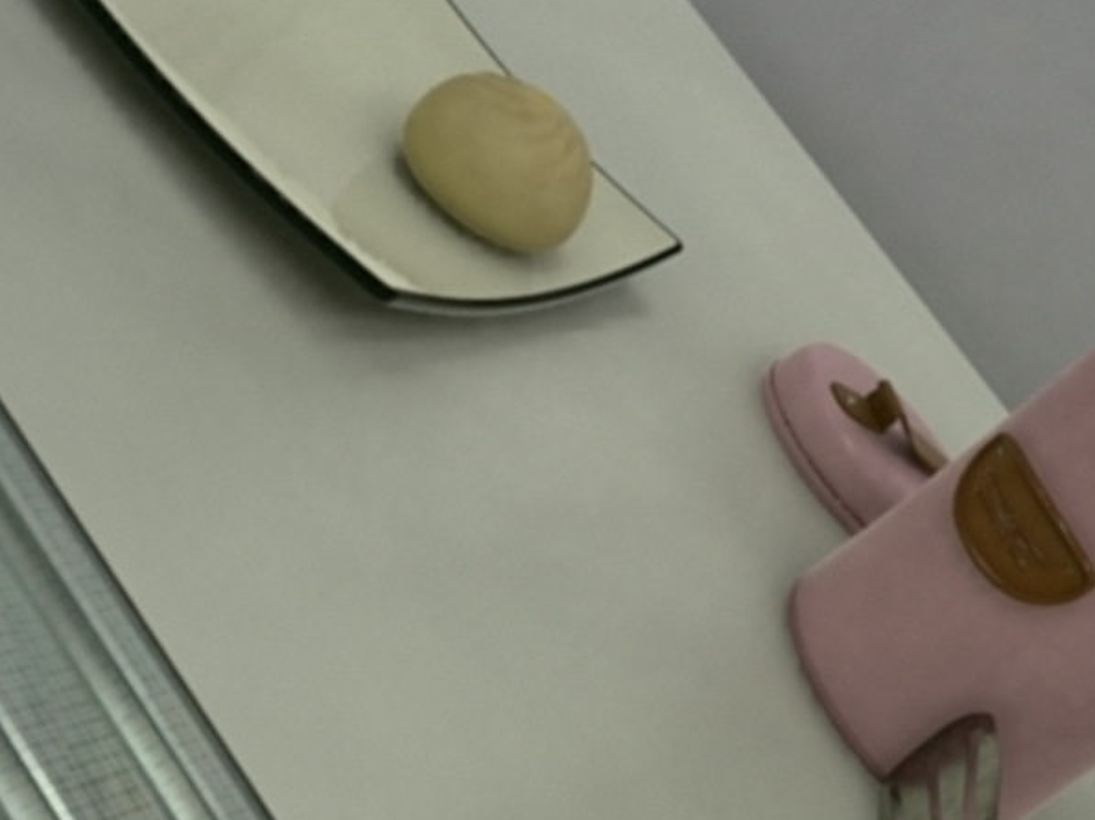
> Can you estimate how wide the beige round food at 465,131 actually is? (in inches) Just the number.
2.3
